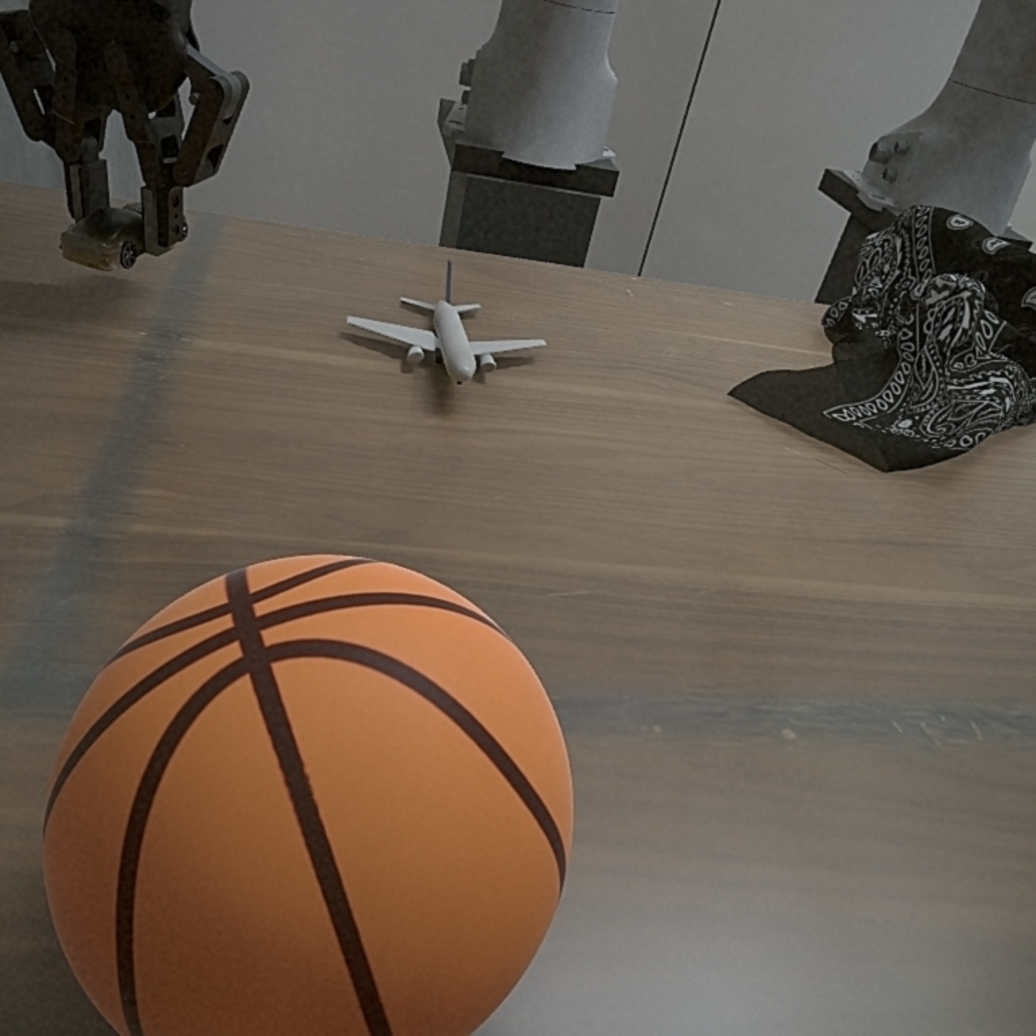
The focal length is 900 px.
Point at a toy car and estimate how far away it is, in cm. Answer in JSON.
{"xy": [107, 246], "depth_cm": 46.7}
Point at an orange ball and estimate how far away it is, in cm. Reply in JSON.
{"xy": [360, 757], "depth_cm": 15.9}
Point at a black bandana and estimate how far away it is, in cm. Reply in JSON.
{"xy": [917, 398], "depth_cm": 59.0}
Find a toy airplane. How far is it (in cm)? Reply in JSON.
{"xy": [447, 316], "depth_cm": 54.7}
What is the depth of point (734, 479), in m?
0.49
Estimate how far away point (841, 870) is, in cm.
29.3
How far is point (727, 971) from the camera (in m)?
0.26
